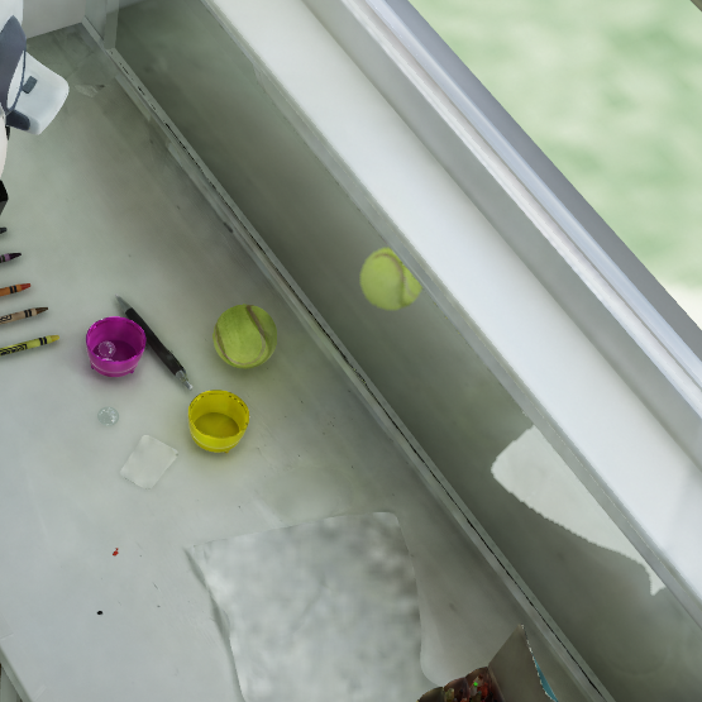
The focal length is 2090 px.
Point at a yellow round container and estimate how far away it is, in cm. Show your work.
Location: (215, 424)
Edge pixels: (202, 448), (230, 392)
Apparent size = √((230 − 202)² + (448 − 392)²) = 63 px
Real size ≈ 6.1 cm
Depth = focal length × real size / apparent size = 2090 × 6.1 / 63 = 202.4 cm
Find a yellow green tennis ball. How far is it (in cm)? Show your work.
Location: (249, 334)
Edge pixels: (244, 303), (244, 369)
Apparent size = 369 − 303 = 66 px
Real size ≈ 6.4 cm
Depth = focal length × real size / apparent size = 2090 × 6.4 / 66 = 202.7 cm
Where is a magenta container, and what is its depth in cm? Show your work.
Location: (120, 338)
Edge pixels: (115, 316), (115, 376)
Apparent size = 376 − 316 = 60 px
Real size ≈ 6.1 cm
Depth = focal length × real size / apparent size = 2090 × 6.1 / 60 = 212.5 cm
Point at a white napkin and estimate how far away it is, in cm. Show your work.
Location: (318, 643)
Edge pixels: (230, 640), (418, 599)
Apparent size = √((418 − 230)² + (640 − 599)²) = 192 px
Real size ≈ 18.3 cm
Depth = focal length × real size / apparent size = 2090 × 18.3 / 192 = 199.2 cm
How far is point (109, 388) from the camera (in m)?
2.041
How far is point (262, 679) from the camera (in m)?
1.844
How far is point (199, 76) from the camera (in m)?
2.150
